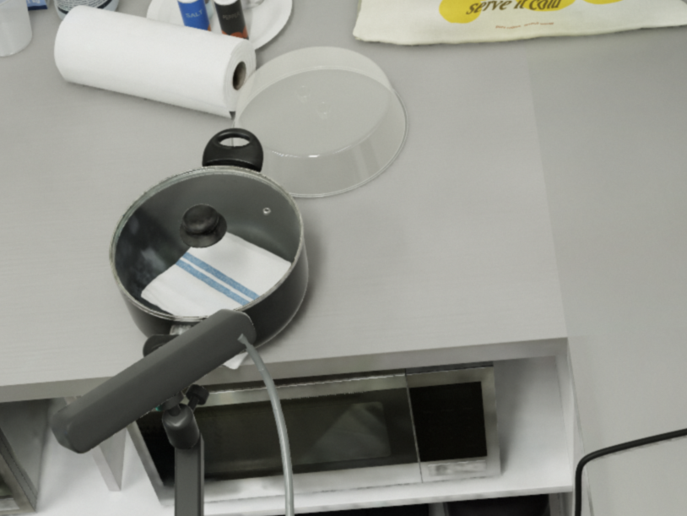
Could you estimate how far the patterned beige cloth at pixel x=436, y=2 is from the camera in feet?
approximately 7.2 feet
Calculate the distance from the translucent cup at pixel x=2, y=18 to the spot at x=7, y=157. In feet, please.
approximately 0.7 feet
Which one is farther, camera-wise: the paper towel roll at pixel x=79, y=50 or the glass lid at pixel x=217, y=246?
the paper towel roll
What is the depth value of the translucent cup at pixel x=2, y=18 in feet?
approximately 7.2 feet
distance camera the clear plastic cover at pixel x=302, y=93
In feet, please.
approximately 6.7 feet
